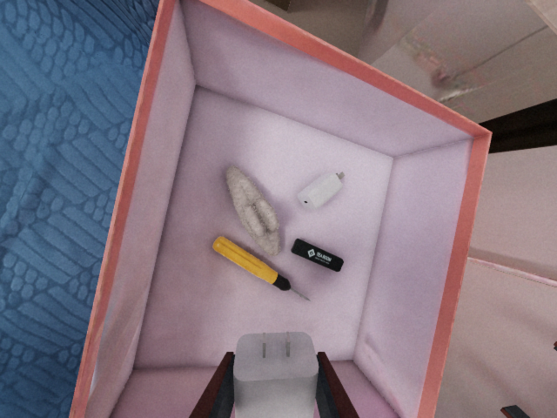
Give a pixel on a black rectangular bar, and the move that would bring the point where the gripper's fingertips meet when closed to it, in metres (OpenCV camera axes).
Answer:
(336,263), offset (0.083, -0.019, 0.156)

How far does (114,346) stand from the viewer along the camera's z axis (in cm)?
14.5

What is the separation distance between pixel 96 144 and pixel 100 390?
0.22 metres

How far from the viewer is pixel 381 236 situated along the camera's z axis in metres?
0.30

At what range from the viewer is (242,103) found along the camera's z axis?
237mm

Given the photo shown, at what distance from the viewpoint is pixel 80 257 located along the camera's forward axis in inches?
7.89

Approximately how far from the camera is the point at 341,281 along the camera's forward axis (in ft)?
0.96

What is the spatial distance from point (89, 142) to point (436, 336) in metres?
0.42

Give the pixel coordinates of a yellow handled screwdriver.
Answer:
[282,284]

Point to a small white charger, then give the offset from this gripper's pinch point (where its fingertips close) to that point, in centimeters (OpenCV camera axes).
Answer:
(316, 189), offset (4.6, -11.8, 11.4)

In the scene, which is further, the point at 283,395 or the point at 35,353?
the point at 35,353

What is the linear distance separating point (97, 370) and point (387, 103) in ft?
1.02

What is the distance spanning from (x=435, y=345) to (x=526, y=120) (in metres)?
0.26

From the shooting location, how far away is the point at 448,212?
22.1 cm

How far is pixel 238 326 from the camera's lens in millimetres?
250

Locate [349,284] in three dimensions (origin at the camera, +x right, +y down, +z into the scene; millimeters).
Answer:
(110, 117, 298)

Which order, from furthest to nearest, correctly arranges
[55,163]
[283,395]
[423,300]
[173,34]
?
[423,300] → [55,163] → [173,34] → [283,395]

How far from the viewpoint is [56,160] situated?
18.9cm

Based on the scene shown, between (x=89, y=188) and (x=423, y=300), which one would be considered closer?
(x=89, y=188)

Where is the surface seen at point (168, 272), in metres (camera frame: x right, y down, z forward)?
(-0.127, 0.073, 0.222)
